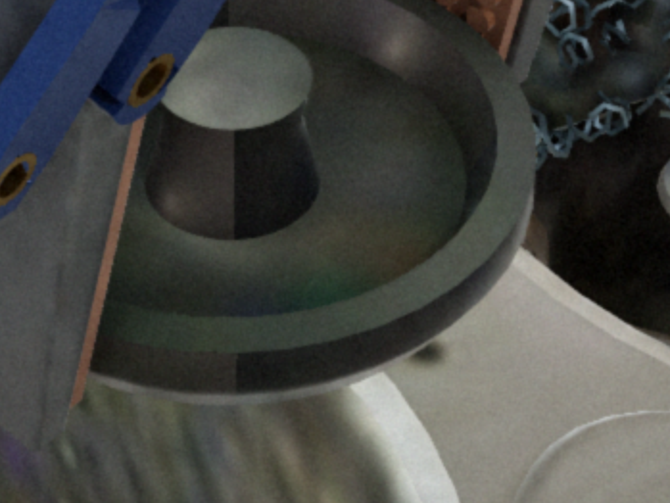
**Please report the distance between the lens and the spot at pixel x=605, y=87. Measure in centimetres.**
90 cm

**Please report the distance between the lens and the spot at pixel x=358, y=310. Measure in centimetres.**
57 cm

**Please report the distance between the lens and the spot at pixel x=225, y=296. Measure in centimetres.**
58 cm

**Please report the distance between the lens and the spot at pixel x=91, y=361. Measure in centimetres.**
57 cm

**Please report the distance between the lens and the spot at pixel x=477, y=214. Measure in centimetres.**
58 cm

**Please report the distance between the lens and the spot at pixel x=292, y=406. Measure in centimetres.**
67 cm

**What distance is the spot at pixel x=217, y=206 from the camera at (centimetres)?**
58 cm

